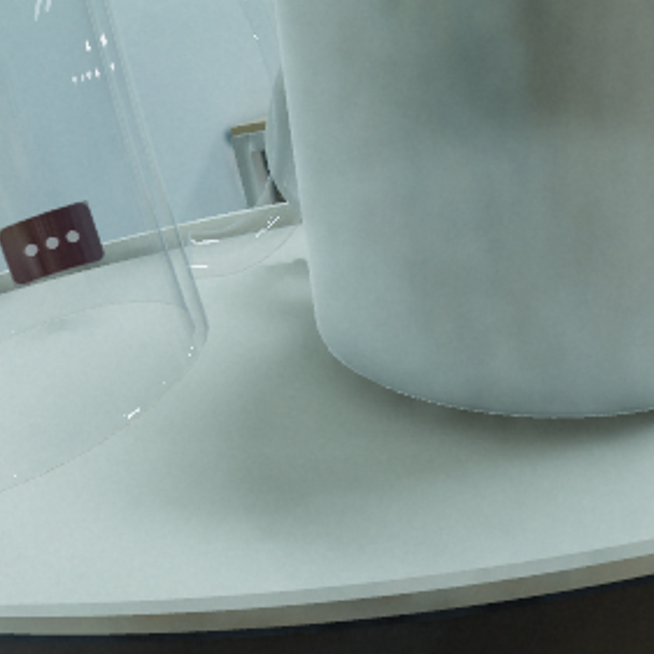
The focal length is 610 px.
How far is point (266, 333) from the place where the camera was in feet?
0.352

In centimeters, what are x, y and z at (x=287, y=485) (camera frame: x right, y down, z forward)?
(-0.5, 1.8, 6.7)

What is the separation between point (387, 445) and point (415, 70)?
43 millimetres

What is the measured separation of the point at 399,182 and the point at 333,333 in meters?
0.028

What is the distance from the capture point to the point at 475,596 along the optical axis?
0.051 meters

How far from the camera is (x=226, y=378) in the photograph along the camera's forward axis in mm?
95

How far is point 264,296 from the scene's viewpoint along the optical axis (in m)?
0.125

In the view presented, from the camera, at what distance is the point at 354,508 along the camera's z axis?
0.203 feet

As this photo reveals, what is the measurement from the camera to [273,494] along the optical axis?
66mm

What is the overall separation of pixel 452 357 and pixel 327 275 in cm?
2.3

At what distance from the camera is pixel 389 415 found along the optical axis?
7.7 cm

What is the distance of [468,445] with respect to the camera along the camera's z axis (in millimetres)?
68

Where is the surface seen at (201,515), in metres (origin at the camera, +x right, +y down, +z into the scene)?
(-0.014, 0.021, 0.065)

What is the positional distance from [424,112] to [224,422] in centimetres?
4.9

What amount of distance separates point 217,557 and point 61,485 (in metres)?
0.031

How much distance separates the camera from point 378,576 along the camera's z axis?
53 millimetres

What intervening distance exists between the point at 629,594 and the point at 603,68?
0.171 feet

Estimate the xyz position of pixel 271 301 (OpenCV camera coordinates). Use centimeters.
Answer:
(-1.1, -0.5, 12.2)
